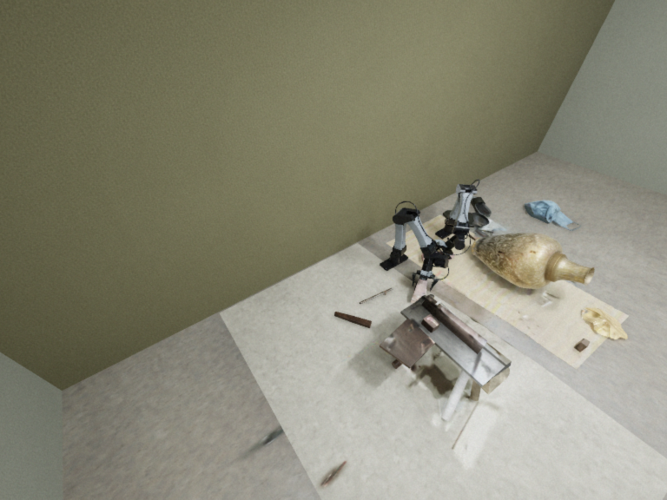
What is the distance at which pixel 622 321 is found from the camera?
1.767 m

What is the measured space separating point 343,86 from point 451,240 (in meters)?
1.166

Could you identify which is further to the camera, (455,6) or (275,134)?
(455,6)

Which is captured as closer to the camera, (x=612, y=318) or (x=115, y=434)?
(x=115, y=434)

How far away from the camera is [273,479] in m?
1.161

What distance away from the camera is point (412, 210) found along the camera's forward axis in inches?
68.96

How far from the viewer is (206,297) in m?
1.588

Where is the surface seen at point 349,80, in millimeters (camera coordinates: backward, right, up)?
(-1376, 63, 782)

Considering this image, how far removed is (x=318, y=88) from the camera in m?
1.300

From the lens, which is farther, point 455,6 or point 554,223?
point 554,223

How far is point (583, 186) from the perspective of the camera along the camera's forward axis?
273.1 cm

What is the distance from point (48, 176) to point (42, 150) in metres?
0.086

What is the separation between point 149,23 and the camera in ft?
2.706

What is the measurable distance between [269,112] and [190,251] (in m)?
0.737

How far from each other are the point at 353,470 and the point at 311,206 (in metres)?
1.258

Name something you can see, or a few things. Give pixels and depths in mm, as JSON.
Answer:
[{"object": "crumpled golden sheet", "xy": [603, 325], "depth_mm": 1691}, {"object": "golden vase", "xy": [510, 260], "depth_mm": 1777}]

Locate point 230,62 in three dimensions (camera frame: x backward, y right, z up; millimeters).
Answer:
(-1023, -376, 674)

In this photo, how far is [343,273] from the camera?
1.962m
